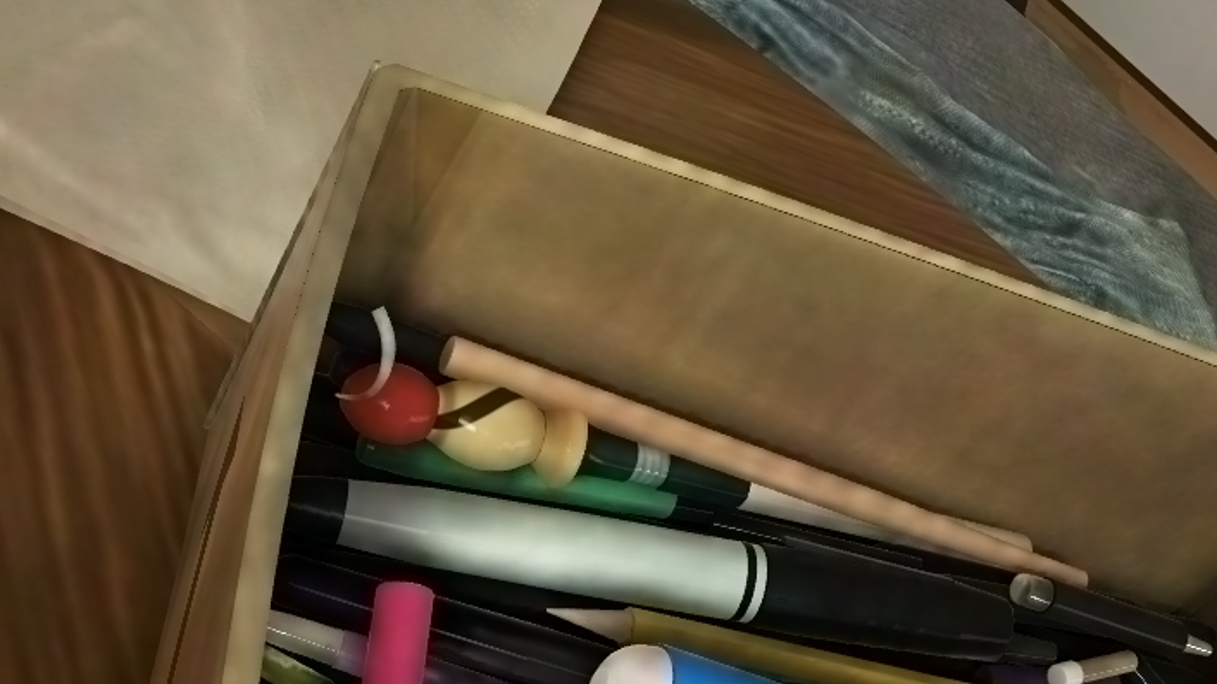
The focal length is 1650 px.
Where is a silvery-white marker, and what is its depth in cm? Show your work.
Pixel: (573, 560)
Opposite edges: (519, 583), (532, 505)
Size in the image = sqrt((532 - 519)^2 + (583 - 505)^2) = 79 px
Actual size ≈ 1.4 cm
Depth = focal length * actual size / size in the image = 1650 * 1.4 / 79 = 29.2 cm
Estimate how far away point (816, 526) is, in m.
0.33
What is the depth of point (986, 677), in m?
0.33
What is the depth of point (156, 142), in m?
0.35
